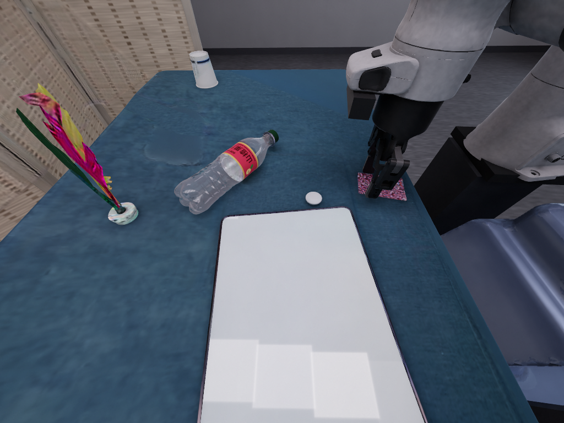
distance from camera to the colourful feather shuttlecock at column 60, row 120, in centimetres? -> 25.2
distance from camera to the white cup at column 202, row 65, in centimetres? -> 64.1
distance from camera to the clear plastic bottle at column 196, row 195, in centimetres? -> 32.4
